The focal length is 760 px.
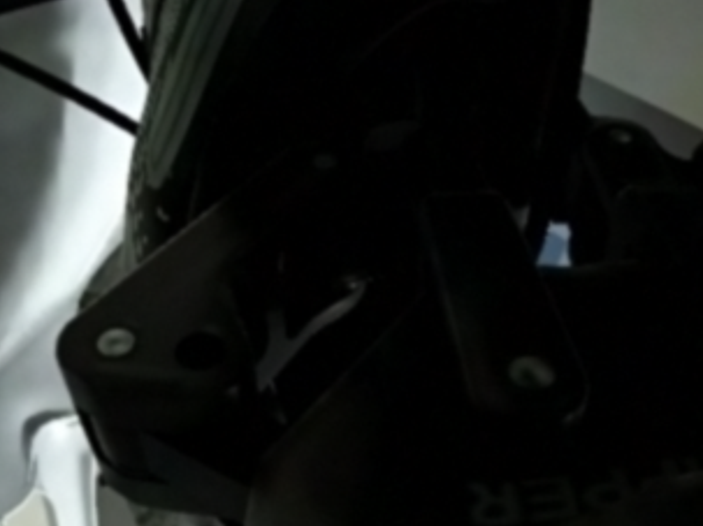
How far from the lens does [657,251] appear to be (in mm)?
91

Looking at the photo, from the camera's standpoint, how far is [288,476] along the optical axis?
74mm

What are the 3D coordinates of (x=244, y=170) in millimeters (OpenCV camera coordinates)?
(-18, -15, 122)

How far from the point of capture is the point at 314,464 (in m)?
0.075

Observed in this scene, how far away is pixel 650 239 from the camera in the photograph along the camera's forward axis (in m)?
0.094

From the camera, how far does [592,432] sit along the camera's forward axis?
0.076 m

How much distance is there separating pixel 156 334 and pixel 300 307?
0.041 meters

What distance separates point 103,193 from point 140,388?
0.927 feet

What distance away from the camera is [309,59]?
10.1cm

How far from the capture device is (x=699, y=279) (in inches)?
3.36

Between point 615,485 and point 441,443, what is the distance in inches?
0.72

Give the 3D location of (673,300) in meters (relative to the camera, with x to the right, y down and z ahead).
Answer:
(0.038, 0.005, 0.085)

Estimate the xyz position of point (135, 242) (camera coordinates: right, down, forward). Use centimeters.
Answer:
(-4.4, -0.4, 14.9)

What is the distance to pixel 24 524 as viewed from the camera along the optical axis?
449mm

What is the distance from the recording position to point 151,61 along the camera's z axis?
0.513 feet

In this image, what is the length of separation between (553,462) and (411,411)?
0.64 inches

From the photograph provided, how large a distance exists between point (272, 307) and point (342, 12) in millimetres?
43
